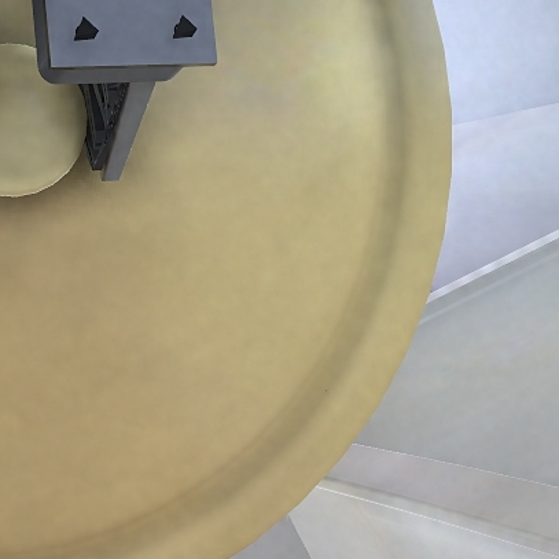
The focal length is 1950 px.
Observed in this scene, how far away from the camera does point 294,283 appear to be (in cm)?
45.1

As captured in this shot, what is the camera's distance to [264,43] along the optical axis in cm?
44.6

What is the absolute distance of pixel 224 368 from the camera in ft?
1.459

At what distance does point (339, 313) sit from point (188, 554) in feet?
0.218

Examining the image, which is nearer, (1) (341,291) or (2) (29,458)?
(2) (29,458)

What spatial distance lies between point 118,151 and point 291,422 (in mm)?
90

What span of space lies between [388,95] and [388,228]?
0.105ft

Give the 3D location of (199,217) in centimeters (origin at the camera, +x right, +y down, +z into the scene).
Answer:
(-1.8, -1.4, 43.8)

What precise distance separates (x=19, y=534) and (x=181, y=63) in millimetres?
161

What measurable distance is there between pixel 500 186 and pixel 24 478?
0.470 metres

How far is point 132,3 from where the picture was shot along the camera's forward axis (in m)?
0.307

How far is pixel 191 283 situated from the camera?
43.8 centimetres

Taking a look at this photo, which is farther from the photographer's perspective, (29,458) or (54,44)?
(29,458)

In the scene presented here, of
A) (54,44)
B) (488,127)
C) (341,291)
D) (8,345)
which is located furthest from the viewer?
(488,127)

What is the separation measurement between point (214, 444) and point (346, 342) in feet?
0.136

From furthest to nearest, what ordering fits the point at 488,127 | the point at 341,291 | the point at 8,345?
the point at 488,127, the point at 341,291, the point at 8,345

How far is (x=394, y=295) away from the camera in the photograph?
0.465 metres

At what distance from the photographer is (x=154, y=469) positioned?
0.442 meters

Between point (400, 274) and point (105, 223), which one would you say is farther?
point (400, 274)

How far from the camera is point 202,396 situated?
1.455 feet

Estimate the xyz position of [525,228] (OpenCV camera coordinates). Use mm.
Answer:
(91, -19, 724)

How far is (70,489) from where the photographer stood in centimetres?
43.5

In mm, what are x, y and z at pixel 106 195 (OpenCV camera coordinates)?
(-38, -18, 429)
